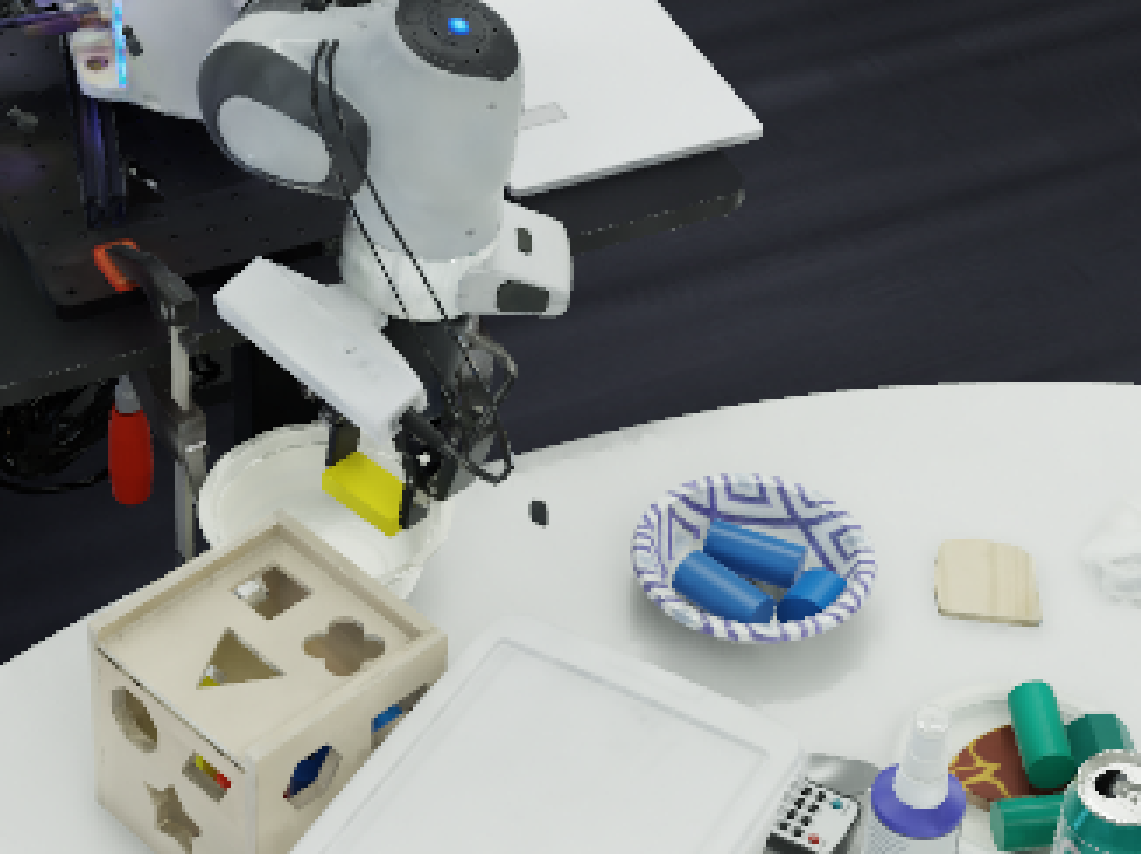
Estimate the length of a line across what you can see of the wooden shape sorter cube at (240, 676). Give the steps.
True span ≈ 19.9 cm
Edge pixels: (119, 821), (342, 556)
Span in pixels = √((342 − 119)² + (821 − 556)²) = 346 px
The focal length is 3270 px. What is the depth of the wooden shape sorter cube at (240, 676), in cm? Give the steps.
Distance from the camera = focal length × true span / span in pixels = 3270 × 19.9 / 346 = 188.1 cm
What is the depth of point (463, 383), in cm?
207.2
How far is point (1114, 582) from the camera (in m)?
2.068
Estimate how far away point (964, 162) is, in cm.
372.9
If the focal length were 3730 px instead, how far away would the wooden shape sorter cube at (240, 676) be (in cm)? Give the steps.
Distance from the camera = focal length × true span / span in pixels = 3730 × 19.9 / 346 = 214.5 cm
